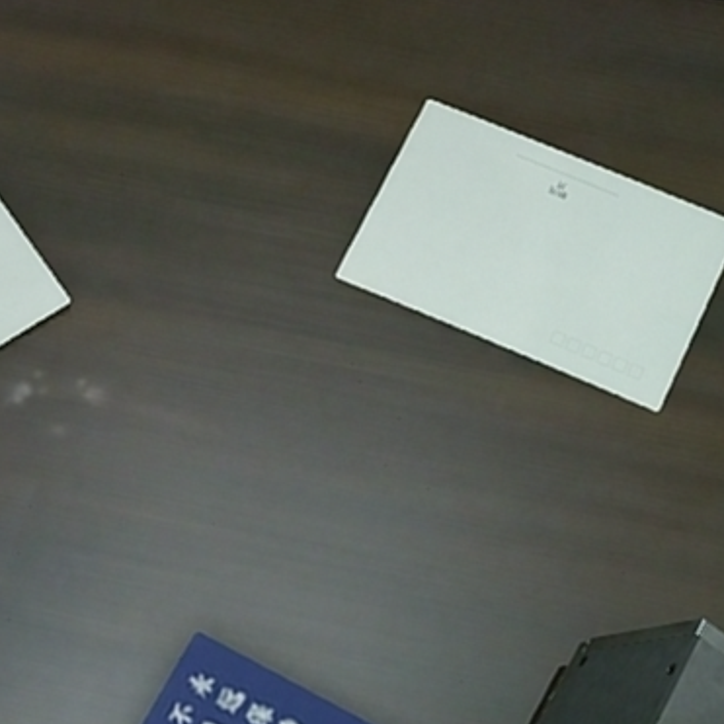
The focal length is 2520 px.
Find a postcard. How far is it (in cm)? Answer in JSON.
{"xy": [451, 233], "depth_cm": 104.2}
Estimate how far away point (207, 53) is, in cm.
108.6
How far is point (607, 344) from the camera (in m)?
1.020
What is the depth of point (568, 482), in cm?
99.4
